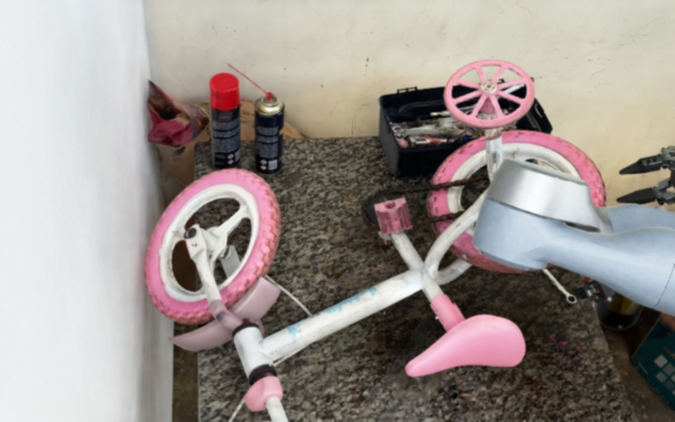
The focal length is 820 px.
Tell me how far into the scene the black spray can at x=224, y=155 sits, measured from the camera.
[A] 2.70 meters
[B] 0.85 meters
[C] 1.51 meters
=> [C]
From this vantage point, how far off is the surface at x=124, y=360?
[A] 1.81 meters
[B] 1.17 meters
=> [B]
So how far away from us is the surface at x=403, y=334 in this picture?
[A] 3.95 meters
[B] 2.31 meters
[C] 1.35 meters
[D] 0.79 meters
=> [C]
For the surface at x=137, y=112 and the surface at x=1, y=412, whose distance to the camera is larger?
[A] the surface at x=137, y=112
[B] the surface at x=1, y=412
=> [A]
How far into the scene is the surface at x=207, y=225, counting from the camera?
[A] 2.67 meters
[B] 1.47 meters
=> [B]
